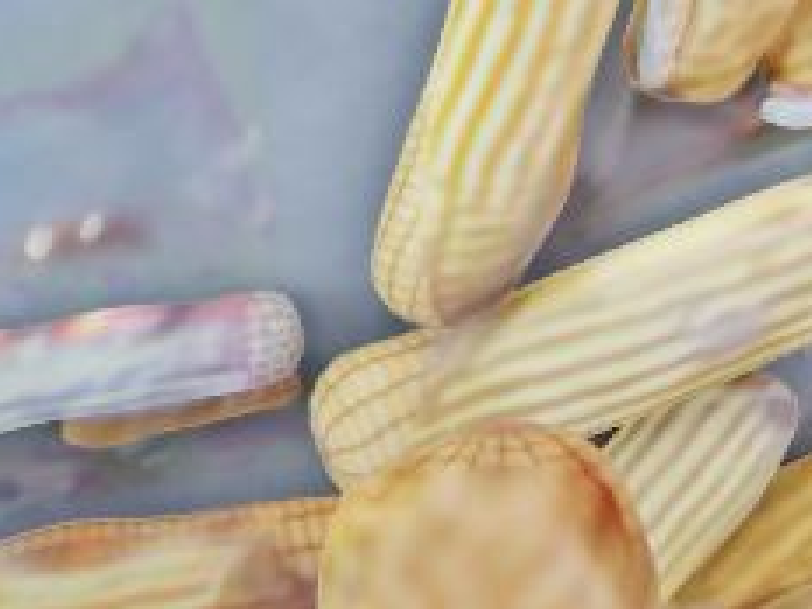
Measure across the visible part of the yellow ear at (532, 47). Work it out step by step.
Real size ~ 4.0 cm
Endpoints: (448, 21), (594, 66)
Apparent size = sqrt((594 - 448)**2 + (66 - 21)**2) = 153 px
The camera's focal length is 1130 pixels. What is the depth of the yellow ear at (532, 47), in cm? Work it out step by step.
Depth = focal length * real size / apparent size = 1130 * 4.0 / 153 = 29.5 cm
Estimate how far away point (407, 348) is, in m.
0.312
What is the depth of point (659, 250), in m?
0.324
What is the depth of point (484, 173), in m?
0.293
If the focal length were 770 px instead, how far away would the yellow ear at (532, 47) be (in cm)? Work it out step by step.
Depth = focal length * real size / apparent size = 770 * 4.0 / 153 = 20.1 cm
